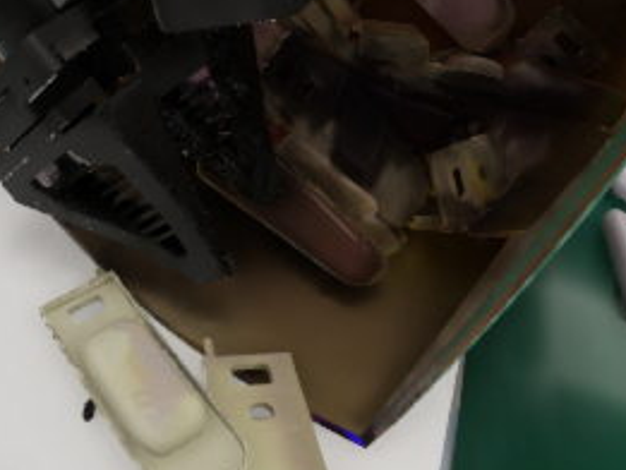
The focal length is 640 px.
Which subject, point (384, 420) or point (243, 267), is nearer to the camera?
point (384, 420)

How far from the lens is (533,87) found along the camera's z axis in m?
0.285

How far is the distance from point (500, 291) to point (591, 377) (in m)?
0.170

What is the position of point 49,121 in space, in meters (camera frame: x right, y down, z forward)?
(-0.077, -0.033, 0.173)

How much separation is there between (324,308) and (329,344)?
1.9cm

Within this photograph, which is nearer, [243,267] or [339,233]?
[339,233]

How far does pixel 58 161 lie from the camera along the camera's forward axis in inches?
7.70

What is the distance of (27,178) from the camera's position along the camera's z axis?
19.1 cm

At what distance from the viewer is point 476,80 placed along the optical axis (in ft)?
0.975

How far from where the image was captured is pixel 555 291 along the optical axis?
1.129ft

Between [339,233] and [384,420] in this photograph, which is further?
[339,233]

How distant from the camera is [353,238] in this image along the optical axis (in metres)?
0.252

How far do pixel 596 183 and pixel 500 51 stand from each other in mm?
179

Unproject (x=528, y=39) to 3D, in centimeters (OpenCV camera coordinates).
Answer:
(10.4, -9.4, 28.4)

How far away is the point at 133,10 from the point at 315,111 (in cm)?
12.7

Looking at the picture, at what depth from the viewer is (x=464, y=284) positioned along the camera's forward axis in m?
0.309

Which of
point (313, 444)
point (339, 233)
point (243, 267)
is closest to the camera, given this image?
point (313, 444)

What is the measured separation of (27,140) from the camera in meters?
0.180

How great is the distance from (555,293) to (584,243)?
6.8 cm

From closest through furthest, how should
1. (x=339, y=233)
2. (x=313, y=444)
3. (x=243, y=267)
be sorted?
(x=313, y=444) < (x=339, y=233) < (x=243, y=267)

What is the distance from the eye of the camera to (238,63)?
0.224 m

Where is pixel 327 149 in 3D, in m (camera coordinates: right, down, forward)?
(0.007, -0.040, 0.299)

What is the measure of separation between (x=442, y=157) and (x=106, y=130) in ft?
0.504
